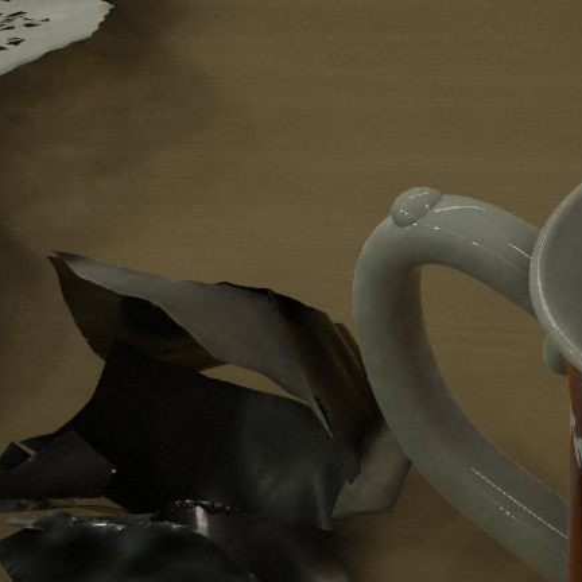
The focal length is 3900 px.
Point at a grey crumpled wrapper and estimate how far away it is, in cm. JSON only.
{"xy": [193, 474], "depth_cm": 68.0}
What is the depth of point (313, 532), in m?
0.64
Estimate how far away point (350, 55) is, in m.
0.83
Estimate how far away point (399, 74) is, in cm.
81.9
